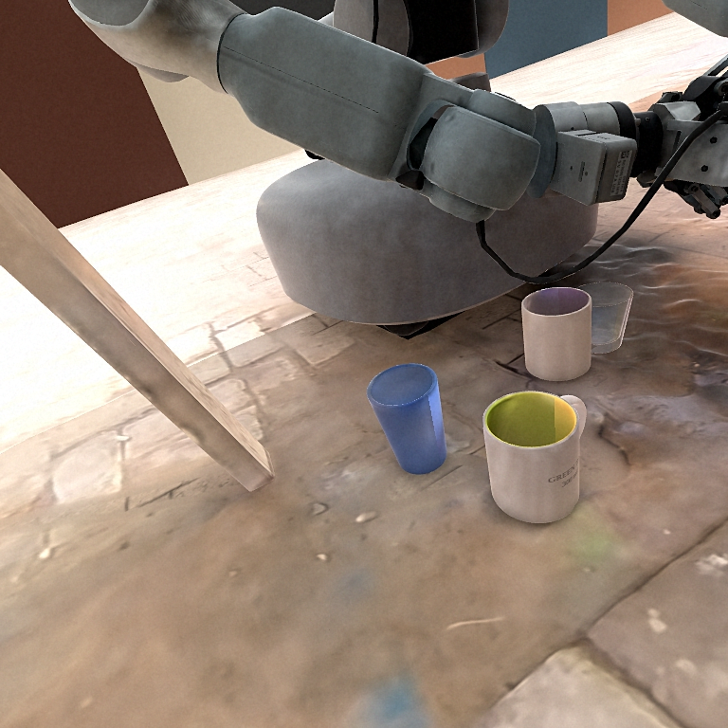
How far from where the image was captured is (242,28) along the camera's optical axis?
40.1 cm

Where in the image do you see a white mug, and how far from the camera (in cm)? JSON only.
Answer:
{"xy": [550, 324], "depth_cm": 55.7}

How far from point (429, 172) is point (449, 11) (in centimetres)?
39.0

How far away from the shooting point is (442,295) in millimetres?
644

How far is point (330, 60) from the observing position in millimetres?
378

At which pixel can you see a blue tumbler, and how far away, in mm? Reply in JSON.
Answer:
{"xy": [423, 433], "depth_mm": 482}

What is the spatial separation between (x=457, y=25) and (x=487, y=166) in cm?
41.3

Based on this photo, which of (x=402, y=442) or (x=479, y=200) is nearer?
(x=479, y=200)

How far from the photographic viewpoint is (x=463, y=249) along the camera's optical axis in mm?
615

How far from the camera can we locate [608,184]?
331 mm

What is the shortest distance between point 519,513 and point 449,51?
608 millimetres

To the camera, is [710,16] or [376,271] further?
[710,16]

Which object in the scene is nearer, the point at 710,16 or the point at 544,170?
the point at 544,170

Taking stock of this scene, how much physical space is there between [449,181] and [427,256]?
0.237m

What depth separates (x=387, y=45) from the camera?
599 millimetres

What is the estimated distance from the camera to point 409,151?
0.406m

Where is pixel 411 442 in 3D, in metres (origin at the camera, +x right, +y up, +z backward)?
(0.050, -0.082, -0.487)

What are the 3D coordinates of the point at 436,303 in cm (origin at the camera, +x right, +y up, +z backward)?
(10.2, 8.5, -65.1)

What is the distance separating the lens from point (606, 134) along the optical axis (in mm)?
343
